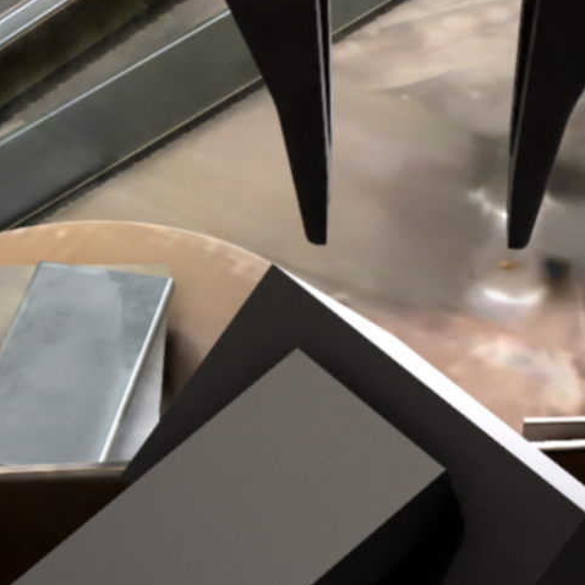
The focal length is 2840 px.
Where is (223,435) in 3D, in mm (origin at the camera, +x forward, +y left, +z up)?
(245, 6, -12)

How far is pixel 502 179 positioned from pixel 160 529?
1.976 ft

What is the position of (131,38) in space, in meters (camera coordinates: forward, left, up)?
(0.891, 0.050, 0.080)

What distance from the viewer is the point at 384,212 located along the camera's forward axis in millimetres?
823

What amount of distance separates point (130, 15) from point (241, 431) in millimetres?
659

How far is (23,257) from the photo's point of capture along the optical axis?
31.00 inches

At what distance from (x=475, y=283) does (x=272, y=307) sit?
0.544 meters

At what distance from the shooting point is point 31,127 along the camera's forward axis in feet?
2.704

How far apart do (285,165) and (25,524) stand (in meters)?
0.335

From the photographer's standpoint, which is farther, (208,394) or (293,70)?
(293,70)

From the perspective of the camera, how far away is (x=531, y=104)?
48.1 centimetres

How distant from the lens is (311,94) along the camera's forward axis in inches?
18.84

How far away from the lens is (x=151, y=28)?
2.936 ft

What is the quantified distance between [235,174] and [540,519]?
1.985ft

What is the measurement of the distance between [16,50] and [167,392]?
14.9cm

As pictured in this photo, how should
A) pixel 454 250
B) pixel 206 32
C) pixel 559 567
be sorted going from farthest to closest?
pixel 206 32 > pixel 454 250 > pixel 559 567

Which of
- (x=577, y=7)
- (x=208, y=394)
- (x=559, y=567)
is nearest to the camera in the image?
(x=559, y=567)

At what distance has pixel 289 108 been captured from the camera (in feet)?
1.578

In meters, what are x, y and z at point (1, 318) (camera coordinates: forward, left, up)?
(0.760, 0.078, -0.007)

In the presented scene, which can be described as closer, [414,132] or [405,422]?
[405,422]

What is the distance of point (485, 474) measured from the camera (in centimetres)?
24.0

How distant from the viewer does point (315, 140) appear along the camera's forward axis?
0.486m

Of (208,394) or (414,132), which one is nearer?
(208,394)
